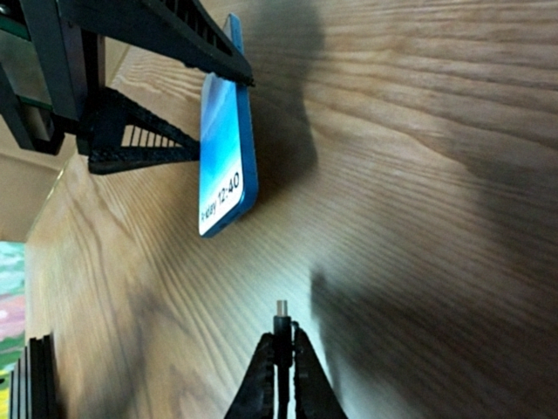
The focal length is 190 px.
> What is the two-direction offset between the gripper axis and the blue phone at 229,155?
Correction is 30 millimeters to the left and 77 millimeters up.
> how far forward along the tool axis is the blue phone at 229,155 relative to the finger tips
Looks like 51 millimeters.
